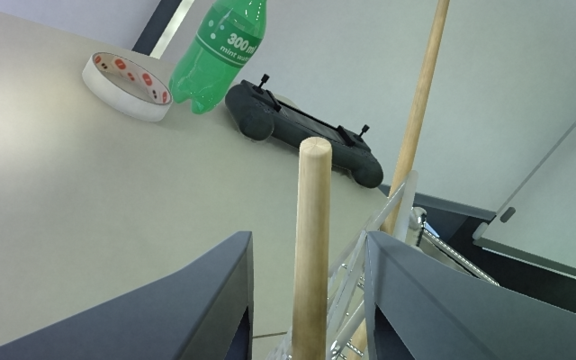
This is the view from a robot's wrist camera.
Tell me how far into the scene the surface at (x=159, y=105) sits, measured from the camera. About 24.8 inches
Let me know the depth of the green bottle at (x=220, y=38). About 26.5 inches
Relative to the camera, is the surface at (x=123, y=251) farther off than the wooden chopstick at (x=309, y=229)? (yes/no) Yes
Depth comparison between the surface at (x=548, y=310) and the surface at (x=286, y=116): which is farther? The surface at (x=286, y=116)
